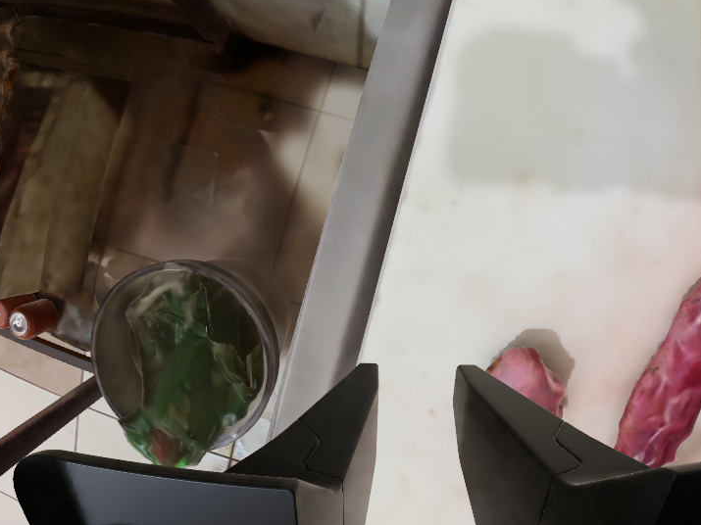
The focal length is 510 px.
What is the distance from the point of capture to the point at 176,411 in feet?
2.29

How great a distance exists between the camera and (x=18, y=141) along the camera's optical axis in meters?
0.79

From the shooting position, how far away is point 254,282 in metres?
0.92

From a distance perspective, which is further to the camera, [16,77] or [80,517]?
[16,77]

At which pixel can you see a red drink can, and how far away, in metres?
[36,315], 0.937 metres

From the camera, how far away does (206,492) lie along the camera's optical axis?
3.6 centimetres

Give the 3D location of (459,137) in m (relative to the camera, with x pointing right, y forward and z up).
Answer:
(0.050, 0.227, 0.058)

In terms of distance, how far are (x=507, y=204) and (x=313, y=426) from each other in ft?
0.60

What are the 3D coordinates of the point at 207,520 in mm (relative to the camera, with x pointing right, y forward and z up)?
(-12, 37, -21)

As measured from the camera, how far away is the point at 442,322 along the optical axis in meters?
0.24

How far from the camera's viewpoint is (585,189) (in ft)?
0.75

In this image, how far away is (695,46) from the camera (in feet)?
0.72

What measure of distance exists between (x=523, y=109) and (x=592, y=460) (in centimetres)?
19.9

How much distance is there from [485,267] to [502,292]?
1.5 cm

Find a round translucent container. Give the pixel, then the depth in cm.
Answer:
(191, 414), 71.5 cm

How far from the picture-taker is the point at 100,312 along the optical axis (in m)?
0.74

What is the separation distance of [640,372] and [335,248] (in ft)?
0.58

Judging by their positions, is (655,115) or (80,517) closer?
(80,517)

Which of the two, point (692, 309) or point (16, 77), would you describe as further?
point (16, 77)
